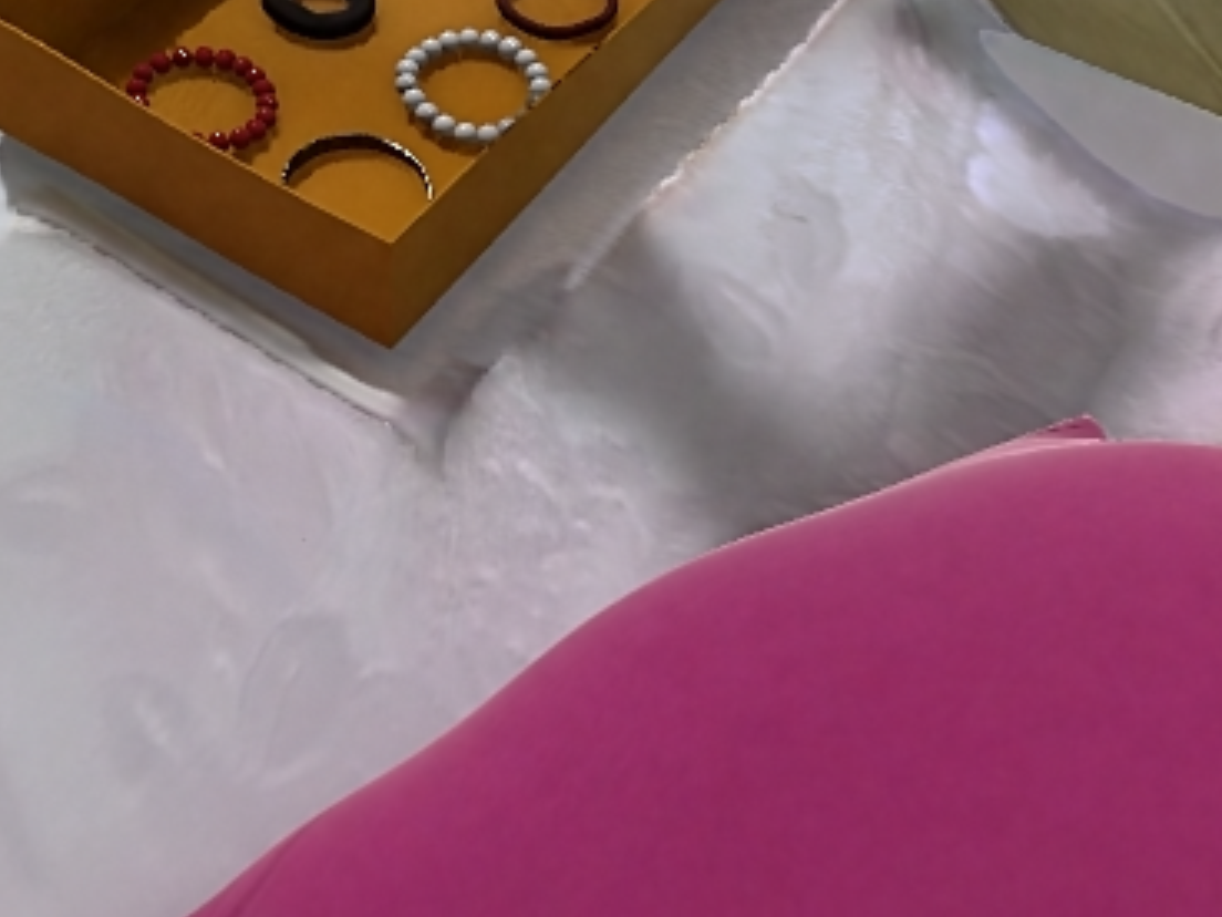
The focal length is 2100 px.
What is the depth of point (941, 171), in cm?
90.7
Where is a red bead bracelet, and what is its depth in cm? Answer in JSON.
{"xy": [180, 61], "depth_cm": 88.1}
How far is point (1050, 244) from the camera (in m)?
0.900
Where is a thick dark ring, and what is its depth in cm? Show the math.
Pixel: (330, 21)
Edge pixels: (259, 0), (374, 0)
Apparent size = 374 - 259 = 115 px
True size: about 4.9 cm
Distance = focal length * true size / apparent size = 2100 * 4.9 / 115 = 89.5 cm
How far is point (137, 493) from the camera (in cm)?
78.5
